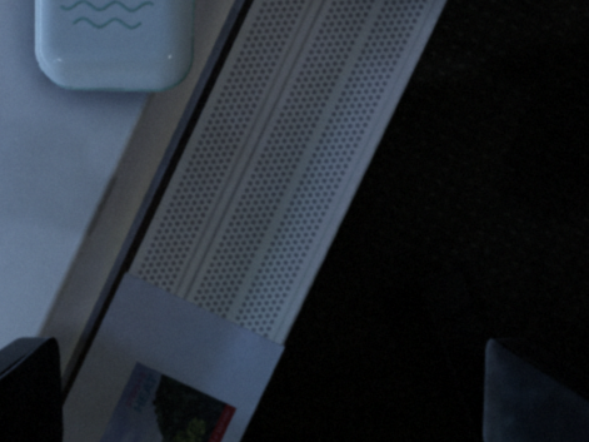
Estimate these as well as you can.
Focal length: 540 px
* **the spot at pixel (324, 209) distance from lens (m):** 0.369
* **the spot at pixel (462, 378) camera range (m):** 0.927
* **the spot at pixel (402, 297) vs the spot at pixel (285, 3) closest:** spot at pixel (285, 3)
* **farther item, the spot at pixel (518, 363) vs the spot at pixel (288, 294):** spot at pixel (288, 294)
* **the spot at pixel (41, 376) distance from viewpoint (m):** 0.088
